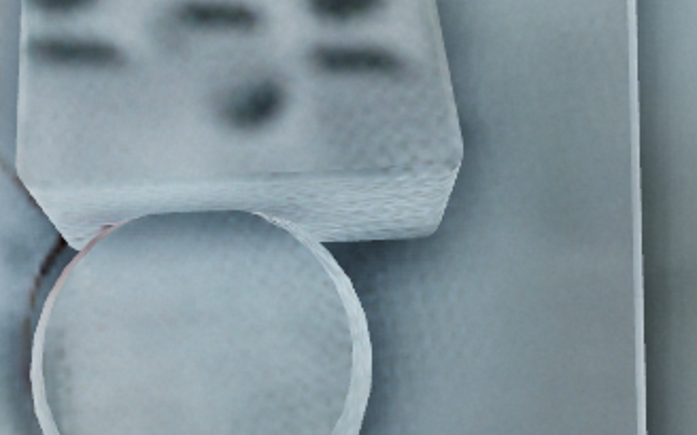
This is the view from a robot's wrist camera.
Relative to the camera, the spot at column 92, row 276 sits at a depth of eleven centimetres.
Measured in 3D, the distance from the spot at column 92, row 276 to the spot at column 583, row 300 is four centimetres.
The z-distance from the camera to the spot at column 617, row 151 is twelve centimetres.
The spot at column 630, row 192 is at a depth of twelve centimetres.
